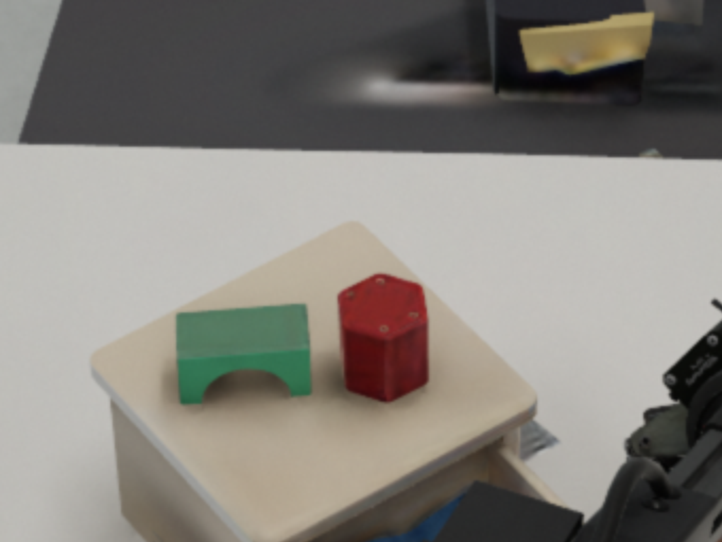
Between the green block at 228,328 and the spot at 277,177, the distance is 0.3 meters.
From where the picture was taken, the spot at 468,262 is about 1.4 meters away.
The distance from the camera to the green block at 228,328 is 1.2 meters.
